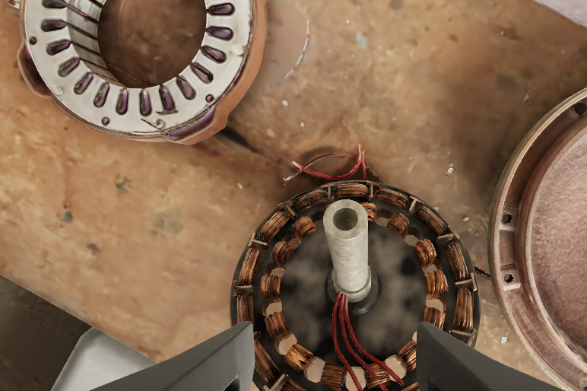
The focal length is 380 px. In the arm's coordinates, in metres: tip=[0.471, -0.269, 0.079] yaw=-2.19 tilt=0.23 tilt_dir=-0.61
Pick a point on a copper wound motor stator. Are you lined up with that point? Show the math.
Copper wound motor stator: at (344, 278)
Where the gripper would land: (338, 277)
Gap right in the image ≈ 0.002 m
Gap up in the image ≈ 0.001 m
Image right, in the arm's axes = (cos(yaw), sin(yaw)) = (cos(-2.19), sin(-2.19)) = (-0.580, -0.814)
Image up, in the arm's axes = (-sin(yaw), cos(yaw)) = (0.814, -0.580)
Move = gap right · image right + gap up · image up = 0.002 · (-0.580, -0.814) + 0.001 · (0.814, -0.580) = (0.000, -0.002) m
New position = tip + move = (0.471, -0.269) + (0.000, -0.002) = (0.471, -0.271) m
Distance to move = √(0.000² + (-0.002)²) = 0.002 m
Lined up (within 0.02 m)? 0.002 < 0.02, so yes
